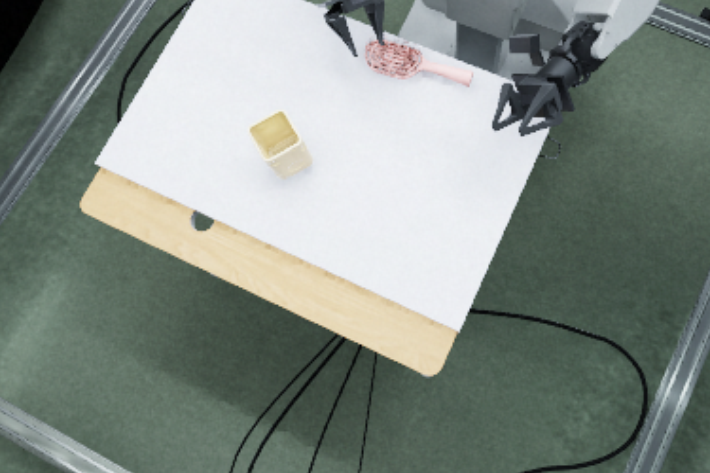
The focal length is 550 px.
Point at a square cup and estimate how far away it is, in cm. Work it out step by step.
Location: (284, 139)
Edge pixels: (264, 117), (296, 173)
Size in the image = sqrt((296 - 264)^2 + (173 - 117)^2) = 64 px
True size: about 12.2 cm
Depth = focal length * true size / size in the image = 550 * 12.2 / 64 = 104.8 cm
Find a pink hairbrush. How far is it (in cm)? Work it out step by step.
Location: (400, 53)
Edge pixels: (365, 54), (473, 72)
Size in the image = sqrt((473 - 365)^2 + (72 - 54)^2) = 109 px
True size: about 22.1 cm
Depth = focal length * true size / size in the image = 550 * 22.1 / 109 = 111.5 cm
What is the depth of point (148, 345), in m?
1.661
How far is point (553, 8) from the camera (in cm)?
140.3
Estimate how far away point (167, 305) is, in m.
1.686
